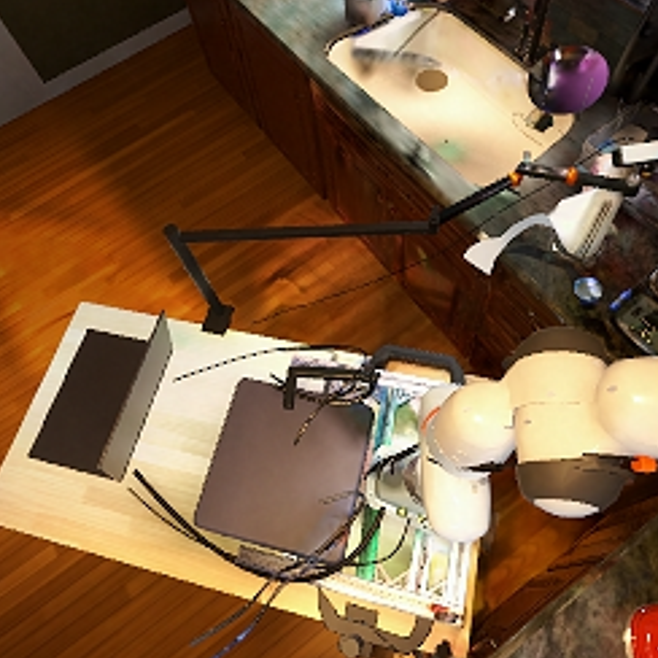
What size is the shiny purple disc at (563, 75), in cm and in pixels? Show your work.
Physical span ≈ 17.7 cm
Edges: (544, 56), (592, 104)
Span in pixels = √((592 - 544)² + (104 - 56)²) = 68 px
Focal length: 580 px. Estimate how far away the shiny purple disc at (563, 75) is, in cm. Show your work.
Depth = focal length · physical span / span in pixels = 580 · 17.7 / 68 = 151.0 cm
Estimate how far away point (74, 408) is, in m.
1.483
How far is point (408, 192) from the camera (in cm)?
174.7
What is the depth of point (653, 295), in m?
1.164
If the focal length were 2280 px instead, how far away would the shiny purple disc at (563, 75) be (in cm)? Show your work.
Depth = focal length · physical span / span in pixels = 2280 · 17.7 / 68 = 593.5 cm
